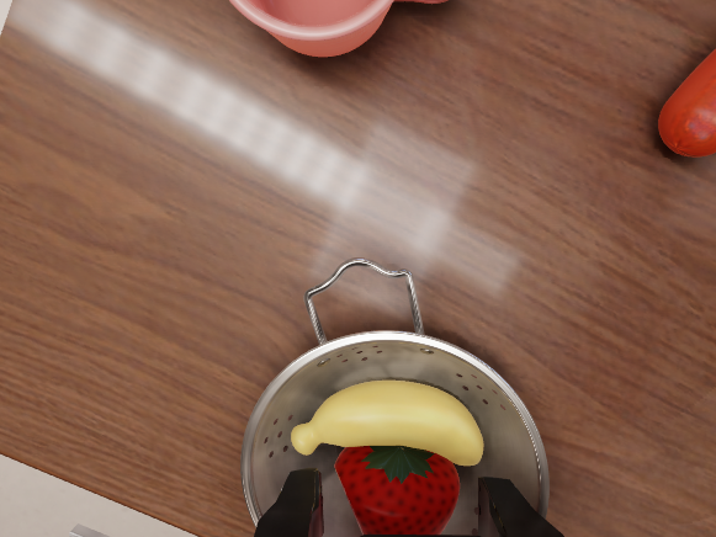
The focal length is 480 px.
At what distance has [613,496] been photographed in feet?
0.659

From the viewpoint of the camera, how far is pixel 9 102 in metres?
0.185

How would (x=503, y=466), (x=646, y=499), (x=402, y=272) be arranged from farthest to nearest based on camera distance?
(x=646, y=499)
(x=503, y=466)
(x=402, y=272)

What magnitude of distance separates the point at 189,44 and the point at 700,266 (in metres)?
0.215

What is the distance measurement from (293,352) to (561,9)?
0.166 m

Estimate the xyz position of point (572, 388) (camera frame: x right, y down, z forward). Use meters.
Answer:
(0.087, 0.049, 0.195)

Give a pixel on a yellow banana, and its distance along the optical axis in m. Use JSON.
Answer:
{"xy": [364, 414], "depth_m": 0.169}

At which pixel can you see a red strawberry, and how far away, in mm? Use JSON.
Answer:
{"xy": [412, 503], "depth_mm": 156}

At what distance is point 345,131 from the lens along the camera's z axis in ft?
0.602

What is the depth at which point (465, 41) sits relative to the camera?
0.178 metres

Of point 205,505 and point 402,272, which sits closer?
point 402,272

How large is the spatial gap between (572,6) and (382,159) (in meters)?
0.090

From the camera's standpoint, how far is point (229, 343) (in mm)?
195

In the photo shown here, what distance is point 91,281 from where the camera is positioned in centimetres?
19.3

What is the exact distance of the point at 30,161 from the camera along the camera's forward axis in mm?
188

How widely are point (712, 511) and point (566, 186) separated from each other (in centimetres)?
15.2

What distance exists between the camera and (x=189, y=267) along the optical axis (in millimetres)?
192

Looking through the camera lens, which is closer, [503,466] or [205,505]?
[503,466]

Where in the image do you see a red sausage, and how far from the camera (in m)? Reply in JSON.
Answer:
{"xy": [694, 110], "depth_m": 0.159}

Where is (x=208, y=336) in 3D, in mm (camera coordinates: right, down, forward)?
(-60, 27, 195)
